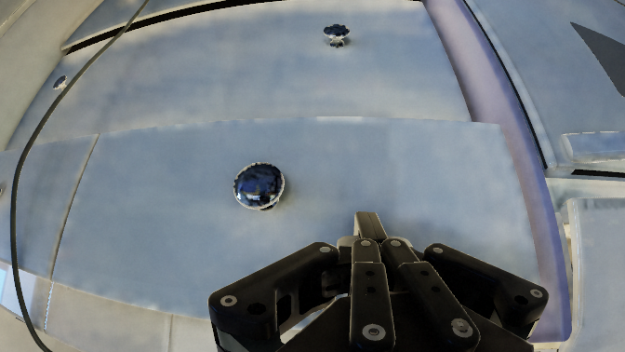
TCP correction for the oven door at x=537, y=35:
22 centimeters to the right, then 17 centimeters up
TCP correction for pixel x=555, y=164:
15 centimeters to the right, then 4 centimeters up
TCP correction for pixel x=227, y=111:
12 centimeters to the left, then 6 centimeters up
TCP correction for pixel x=26, y=165:
38 centimeters to the left, then 3 centimeters up
the oven door at x=537, y=35 forward offset from fingertips along the gripper's axis:
13 centimeters
forward TCP travel left to pixel x=26, y=165:
8 centimeters
